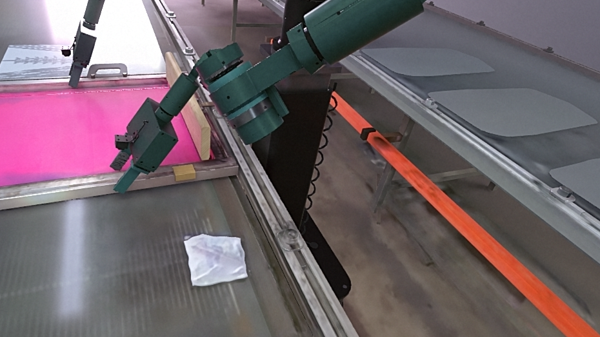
Measured in 3D, the distance from pixel (346, 109) to the wooden squeegee at pixel (192, 115) is 1.13 meters.
Weighing the wooden squeegee at pixel (192, 115) against the flat grey panel at pixel (417, 64) for camera distance, the nearer is the wooden squeegee.
The camera sees the white rag at pixel (217, 258) at a depth of 0.69 meters.
Pixel (143, 196) is at a depth of 0.79 meters.
Of pixel (53, 154) and pixel (544, 152), the one farther from the camera is pixel (544, 152).
